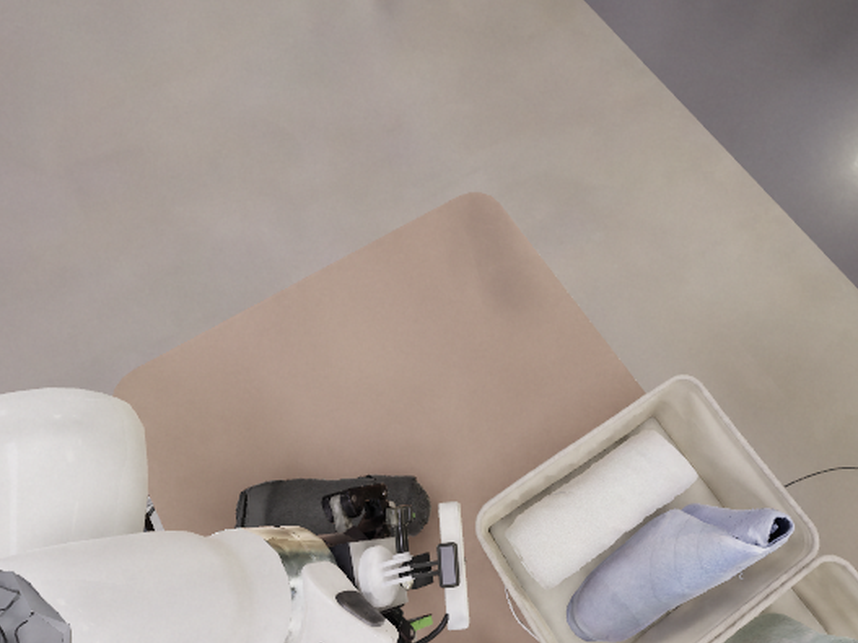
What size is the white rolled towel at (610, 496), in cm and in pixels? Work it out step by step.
Real size ≈ 21.1 cm
Edges: (521, 562), (675, 449)
Size in the image = √((675 - 521)² + (562 - 449)²) = 191 px
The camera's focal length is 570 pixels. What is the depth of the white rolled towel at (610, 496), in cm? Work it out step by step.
Depth = focal length × real size / size in the image = 570 × 21.1 / 191 = 63.0 cm
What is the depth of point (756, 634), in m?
0.582
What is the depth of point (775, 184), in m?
1.922
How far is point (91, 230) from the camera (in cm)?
190.1
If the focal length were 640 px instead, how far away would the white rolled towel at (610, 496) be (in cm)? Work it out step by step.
Depth = focal length × real size / size in the image = 640 × 21.1 / 191 = 70.7 cm
